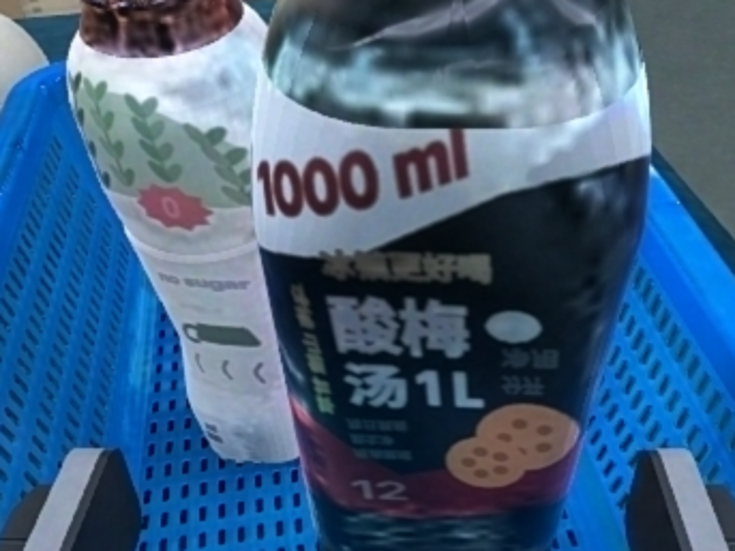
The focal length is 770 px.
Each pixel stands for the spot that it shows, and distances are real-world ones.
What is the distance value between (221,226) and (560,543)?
0.176 meters

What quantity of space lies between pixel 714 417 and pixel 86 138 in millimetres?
209

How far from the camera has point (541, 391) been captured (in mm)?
139

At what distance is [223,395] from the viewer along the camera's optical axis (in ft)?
0.979

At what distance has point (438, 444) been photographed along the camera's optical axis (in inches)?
6.00

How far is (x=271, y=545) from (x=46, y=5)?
0.978 m

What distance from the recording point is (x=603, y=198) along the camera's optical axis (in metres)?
0.112

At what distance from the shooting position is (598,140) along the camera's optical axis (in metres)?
0.108

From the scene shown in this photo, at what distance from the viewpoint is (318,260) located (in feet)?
0.391

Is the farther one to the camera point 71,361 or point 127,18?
point 71,361

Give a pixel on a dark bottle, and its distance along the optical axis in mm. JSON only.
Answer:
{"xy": [519, 118], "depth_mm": 104}

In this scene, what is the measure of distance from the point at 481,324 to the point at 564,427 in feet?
0.121

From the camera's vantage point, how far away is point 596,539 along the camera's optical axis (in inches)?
11.44

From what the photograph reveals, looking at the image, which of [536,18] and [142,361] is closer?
[536,18]

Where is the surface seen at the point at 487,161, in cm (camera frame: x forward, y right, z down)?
(10.7, 1.7, -1.6)

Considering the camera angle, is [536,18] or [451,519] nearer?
[536,18]

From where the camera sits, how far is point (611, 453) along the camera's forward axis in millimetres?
297

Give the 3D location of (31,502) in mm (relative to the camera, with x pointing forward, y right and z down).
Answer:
(121, -52, 35)
